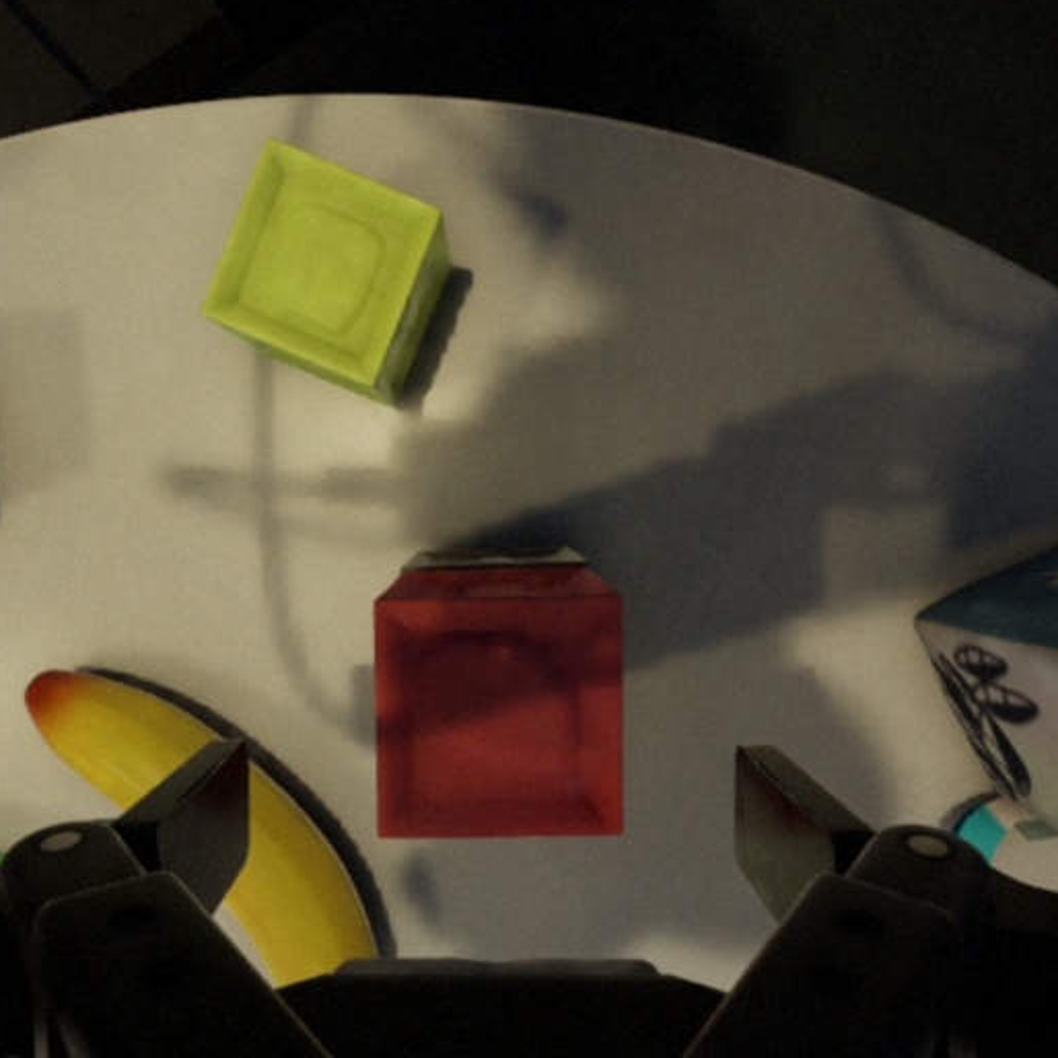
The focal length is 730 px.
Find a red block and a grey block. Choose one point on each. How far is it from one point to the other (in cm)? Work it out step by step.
Red block: at (457, 733), depth ≈ 15.8 cm
Grey block: at (455, 556), depth ≈ 25.8 cm
Offset in the image plane ≈ 3.5 cm
Depth offset = 25.8 − 15.8 = 10.0 cm
Total distance = √(offset in the image plane² + depth offset²) = √(3.5² + 10.0²) = 10.6 cm
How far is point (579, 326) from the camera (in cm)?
25.8
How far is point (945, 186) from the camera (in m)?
0.967
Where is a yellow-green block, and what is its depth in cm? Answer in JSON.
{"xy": [367, 305], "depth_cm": 21.0}
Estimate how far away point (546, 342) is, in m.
0.258
